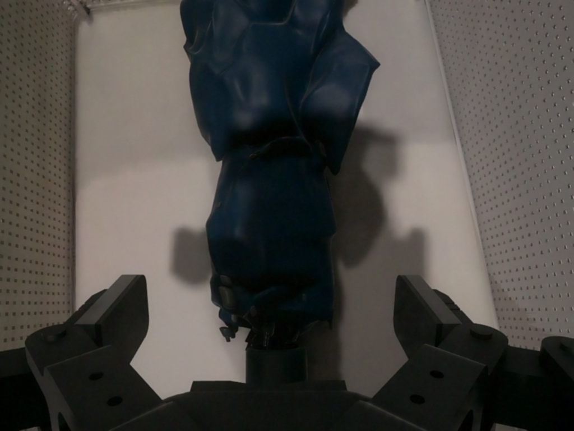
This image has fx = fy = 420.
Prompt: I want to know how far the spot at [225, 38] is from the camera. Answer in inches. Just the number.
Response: 8.8

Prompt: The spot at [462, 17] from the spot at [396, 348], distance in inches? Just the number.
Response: 8.4

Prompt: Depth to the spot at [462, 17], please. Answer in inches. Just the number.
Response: 10.7

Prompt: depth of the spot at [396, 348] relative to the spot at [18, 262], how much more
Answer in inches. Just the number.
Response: 1.8

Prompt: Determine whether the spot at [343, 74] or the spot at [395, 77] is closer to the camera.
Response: spot at [343, 74]

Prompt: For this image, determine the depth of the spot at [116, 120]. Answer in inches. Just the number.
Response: 11.2

